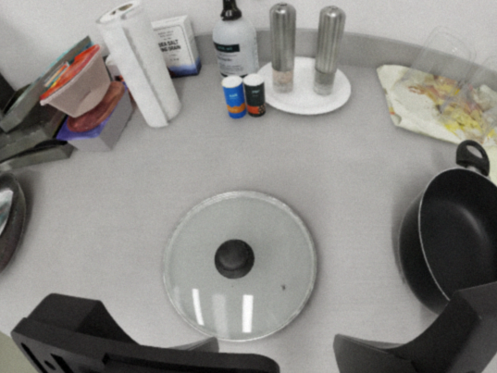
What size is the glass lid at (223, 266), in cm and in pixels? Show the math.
True size ~ 24.3 cm
Edge pixels: (163, 266), (316, 266)
Size in the image = 316 - 163 = 153 px
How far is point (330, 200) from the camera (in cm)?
44.1
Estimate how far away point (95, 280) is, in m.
0.403
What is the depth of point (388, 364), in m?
0.074
